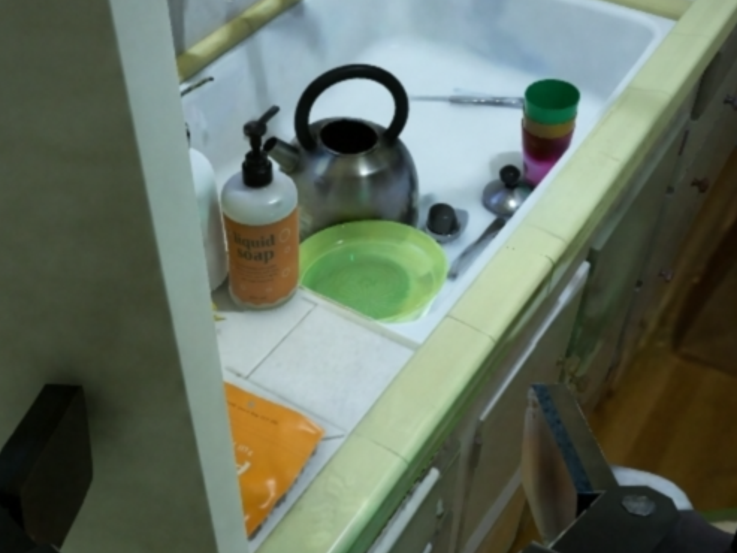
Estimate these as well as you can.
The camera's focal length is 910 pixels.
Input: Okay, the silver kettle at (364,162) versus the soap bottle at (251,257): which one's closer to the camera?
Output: I'd say the soap bottle.
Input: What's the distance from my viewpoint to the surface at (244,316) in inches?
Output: I'd estimate 33.1 inches.
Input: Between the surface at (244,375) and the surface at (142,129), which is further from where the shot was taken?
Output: The surface at (244,375) is more distant.
